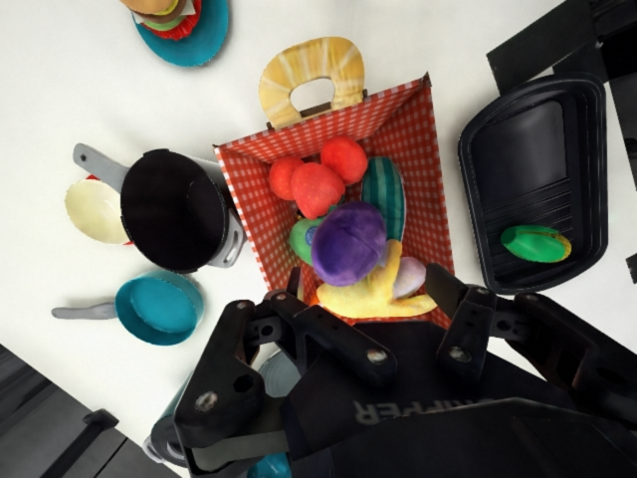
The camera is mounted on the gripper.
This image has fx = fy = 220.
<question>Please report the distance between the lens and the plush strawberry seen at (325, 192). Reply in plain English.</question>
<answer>It's about 20.5 centimetres away.</answer>
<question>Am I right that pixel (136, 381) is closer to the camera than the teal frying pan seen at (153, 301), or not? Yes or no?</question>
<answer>No</answer>
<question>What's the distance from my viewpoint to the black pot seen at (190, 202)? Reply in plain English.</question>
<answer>The black pot seen at (190, 202) sits about 29.5 centimetres away.</answer>
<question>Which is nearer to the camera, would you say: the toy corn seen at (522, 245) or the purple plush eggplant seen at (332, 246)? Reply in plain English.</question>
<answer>It's the purple plush eggplant.</answer>
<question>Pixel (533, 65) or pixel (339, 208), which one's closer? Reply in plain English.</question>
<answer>The closer one is pixel (339, 208).</answer>
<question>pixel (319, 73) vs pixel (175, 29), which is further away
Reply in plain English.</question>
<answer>I think pixel (175, 29).</answer>
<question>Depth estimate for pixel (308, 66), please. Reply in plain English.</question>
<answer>It's 15.8 centimetres away.</answer>
